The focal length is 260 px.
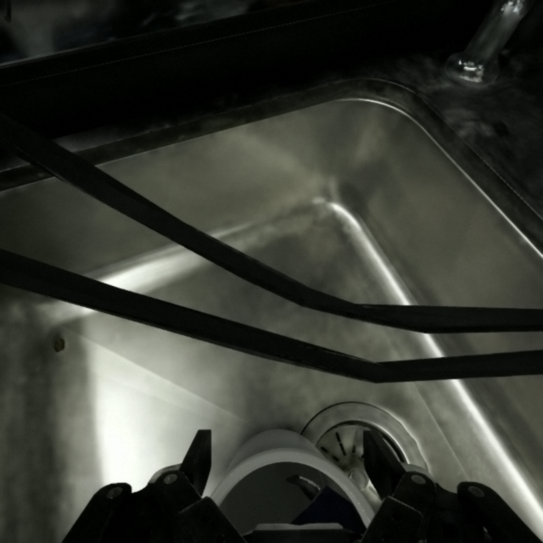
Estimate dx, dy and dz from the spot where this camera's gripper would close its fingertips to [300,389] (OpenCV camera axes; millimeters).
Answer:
(18, 9, 84)

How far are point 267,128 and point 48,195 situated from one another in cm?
16.5

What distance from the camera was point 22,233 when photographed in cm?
20.1

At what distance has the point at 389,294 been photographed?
0.276 m

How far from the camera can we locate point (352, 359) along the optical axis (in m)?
0.065

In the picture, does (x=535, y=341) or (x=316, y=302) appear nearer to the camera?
(x=316, y=302)

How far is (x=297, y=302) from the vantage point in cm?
7.1

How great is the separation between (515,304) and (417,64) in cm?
18.9

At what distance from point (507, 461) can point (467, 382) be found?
0.203ft

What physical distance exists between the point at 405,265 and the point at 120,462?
30.8 centimetres

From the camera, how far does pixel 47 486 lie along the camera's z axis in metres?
0.214

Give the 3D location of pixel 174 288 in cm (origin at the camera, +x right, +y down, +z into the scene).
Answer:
(-10.4, 1.8, 28.4)

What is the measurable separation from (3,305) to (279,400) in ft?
0.898

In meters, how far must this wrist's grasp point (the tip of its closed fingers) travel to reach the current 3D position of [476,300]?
0.168

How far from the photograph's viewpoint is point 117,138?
0.557 ft

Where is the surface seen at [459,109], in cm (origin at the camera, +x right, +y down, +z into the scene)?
(12.9, -11.2, 18.2)

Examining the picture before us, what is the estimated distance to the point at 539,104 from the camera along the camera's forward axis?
184 millimetres

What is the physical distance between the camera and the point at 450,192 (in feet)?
0.622

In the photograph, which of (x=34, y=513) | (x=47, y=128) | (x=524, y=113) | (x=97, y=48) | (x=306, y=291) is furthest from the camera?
(x=34, y=513)

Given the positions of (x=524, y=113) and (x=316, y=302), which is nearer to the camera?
(x=316, y=302)

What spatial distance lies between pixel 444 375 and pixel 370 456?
106 millimetres

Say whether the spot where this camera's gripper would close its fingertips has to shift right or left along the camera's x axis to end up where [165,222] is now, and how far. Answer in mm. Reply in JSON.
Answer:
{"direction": "left", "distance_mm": 32}

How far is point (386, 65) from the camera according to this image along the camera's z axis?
20.3cm

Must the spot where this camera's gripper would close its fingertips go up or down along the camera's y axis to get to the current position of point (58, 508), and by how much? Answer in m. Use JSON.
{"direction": "down", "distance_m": 0.086}

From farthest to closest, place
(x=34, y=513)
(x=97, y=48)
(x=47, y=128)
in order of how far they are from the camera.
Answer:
(x=34, y=513)
(x=47, y=128)
(x=97, y=48)

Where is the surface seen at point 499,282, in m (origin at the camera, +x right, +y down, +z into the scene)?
(0.153, 0.007, 0.177)

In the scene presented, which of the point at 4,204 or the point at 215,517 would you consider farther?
the point at 4,204
